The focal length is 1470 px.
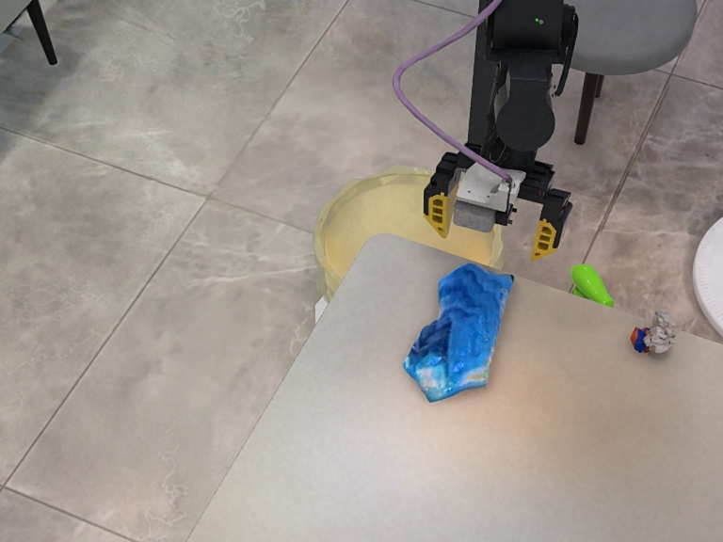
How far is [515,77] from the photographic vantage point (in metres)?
1.398

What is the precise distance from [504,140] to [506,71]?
92mm

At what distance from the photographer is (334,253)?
2.041 m

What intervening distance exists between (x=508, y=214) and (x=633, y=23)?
862 mm

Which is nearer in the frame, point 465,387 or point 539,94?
point 539,94

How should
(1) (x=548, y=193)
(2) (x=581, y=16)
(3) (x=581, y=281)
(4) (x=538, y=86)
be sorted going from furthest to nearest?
(2) (x=581, y=16) > (3) (x=581, y=281) > (1) (x=548, y=193) > (4) (x=538, y=86)

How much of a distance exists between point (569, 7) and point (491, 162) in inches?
6.66

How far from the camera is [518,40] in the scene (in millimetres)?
1451

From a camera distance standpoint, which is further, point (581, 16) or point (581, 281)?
point (581, 16)

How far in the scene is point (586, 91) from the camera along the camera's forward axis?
2388 mm

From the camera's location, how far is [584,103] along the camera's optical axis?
7.898ft

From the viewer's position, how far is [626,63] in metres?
2.198

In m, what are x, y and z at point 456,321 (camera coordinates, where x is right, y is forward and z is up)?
(0.101, 1.575, -0.054)

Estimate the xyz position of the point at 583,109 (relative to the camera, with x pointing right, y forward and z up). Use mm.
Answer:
(363, 2418, 265)

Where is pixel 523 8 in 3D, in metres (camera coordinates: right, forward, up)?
(0.158, 1.436, 0.255)

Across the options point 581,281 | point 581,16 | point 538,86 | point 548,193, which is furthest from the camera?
point 581,16

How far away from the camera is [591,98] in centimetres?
239.8

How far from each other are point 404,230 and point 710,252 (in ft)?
1.695

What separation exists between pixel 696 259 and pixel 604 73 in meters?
0.326

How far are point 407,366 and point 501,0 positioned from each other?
398 mm

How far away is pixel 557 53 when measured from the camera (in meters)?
1.475

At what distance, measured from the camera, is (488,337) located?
1578 mm

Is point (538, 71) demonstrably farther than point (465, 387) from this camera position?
No
